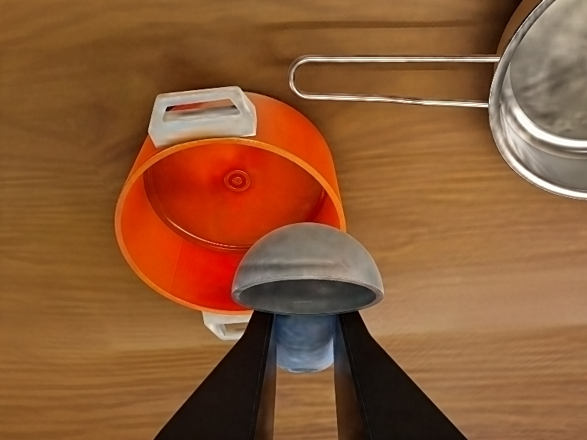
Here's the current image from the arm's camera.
| d(the surface at (x=502, y=6), the silver container at (x=530, y=72)) | 2.9 centimeters. |
| foreground pick, the surface at (x=193, y=226) vs the silver container at (x=530, y=72) | The silver container at (x=530, y=72). |
| farther from viewpoint the surface at (x=5, y=391) vs the surface at (x=502, y=6) | The surface at (x=5, y=391). |
| the surface at (x=157, y=257) distance from viewpoint | 28.0 centimeters. |
| farther item, the surface at (x=501, y=292) vs the surface at (x=93, y=143) | The surface at (x=501, y=292). |
| lens-to-surface at (x=11, y=70) distance | 25.7 centimeters. |
| 3D dist the surface at (x=93, y=143) to the surface at (x=193, y=226) | 5.4 centimeters. |
